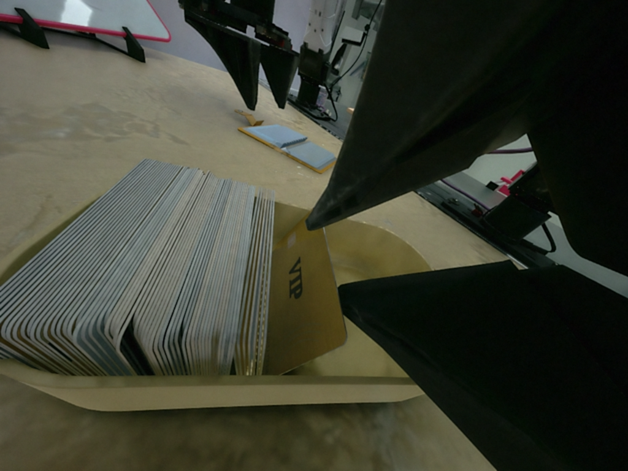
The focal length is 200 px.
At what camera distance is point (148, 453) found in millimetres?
71

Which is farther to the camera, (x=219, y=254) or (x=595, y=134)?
(x=219, y=254)

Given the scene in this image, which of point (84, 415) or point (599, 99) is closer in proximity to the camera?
point (599, 99)

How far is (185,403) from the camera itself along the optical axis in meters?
0.07

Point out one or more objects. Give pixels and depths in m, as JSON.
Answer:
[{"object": "card holder", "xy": [313, 160], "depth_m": 0.312}, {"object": "credit card", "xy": [266, 314], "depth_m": 0.062}]

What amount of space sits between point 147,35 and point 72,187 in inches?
20.87

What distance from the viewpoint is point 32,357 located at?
0.160 ft

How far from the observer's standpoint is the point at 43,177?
13.8 centimetres

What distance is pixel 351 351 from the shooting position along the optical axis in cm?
11.8

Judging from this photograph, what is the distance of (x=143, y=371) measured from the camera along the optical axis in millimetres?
61

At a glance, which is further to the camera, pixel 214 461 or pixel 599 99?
pixel 214 461

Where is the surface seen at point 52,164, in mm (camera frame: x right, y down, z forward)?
(-195, -53, 149)

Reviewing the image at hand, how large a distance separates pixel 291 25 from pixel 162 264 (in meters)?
1.02

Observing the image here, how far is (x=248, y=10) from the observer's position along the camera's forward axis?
0.26m

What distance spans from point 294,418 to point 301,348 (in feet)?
0.12

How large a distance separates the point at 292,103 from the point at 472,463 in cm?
76.0

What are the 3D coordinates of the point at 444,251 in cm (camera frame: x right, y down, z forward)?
(17.0, 2.1, 26.0)

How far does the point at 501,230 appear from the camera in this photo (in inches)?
12.96
